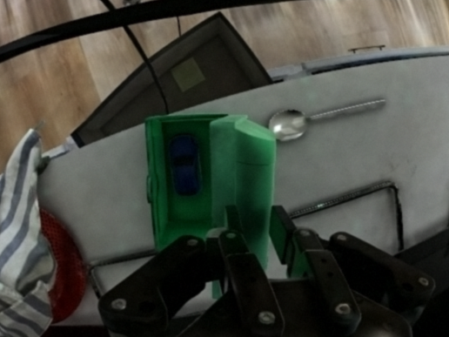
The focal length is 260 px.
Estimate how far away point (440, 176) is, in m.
0.286
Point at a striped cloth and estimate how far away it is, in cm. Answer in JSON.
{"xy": [10, 242], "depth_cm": 28.1}
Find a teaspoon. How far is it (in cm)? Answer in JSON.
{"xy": [287, 125], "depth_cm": 28.0}
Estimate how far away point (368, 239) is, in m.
0.324
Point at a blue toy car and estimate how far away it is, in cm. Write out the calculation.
Position in the image: (190, 177)
Endpoints: (182, 133), (189, 195)
Size in pixels = √((189 - 182)² + (195 - 133)²) = 62 px
Real size ≈ 6.9 cm
Depth = focal length · real size / size in pixels = 260 · 6.9 / 62 = 28.9 cm
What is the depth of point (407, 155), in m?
0.281
